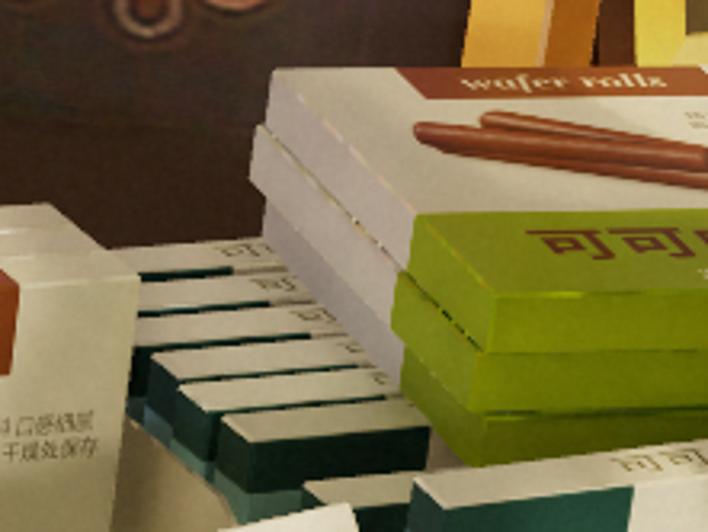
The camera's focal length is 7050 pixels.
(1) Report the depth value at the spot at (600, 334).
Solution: 110.3 cm.
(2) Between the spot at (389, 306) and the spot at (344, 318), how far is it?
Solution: 2.6 cm.
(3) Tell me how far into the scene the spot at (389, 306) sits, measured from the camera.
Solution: 113.1 cm.
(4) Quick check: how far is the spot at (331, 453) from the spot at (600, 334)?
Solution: 4.7 cm.
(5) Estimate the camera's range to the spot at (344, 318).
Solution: 115.6 cm.
